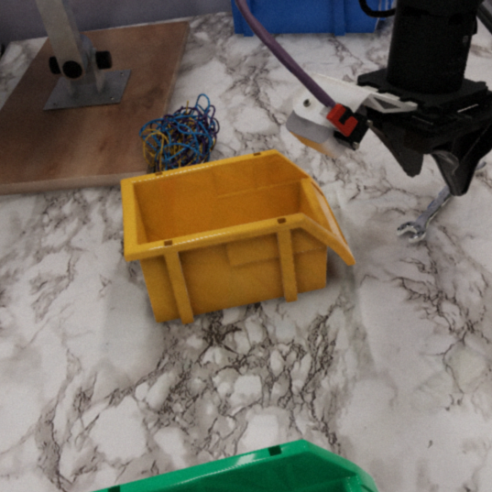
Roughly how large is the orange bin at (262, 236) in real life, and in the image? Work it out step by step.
True span ~ 18.3 cm
Edge pixels: (124, 257), (334, 215)
Apparent span = sqrt((334 - 124)**2 + (257 - 215)**2) = 214 px
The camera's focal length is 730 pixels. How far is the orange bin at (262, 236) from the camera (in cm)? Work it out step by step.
Distance = focal length * true span / apparent span = 730 * 18.3 / 214 = 62.4 cm
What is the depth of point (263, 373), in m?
0.56
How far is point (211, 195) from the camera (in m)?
0.66
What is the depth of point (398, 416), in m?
0.51
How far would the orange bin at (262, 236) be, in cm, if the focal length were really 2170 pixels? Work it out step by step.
Distance = focal length * true span / apparent span = 2170 * 18.3 / 214 = 185.6 cm
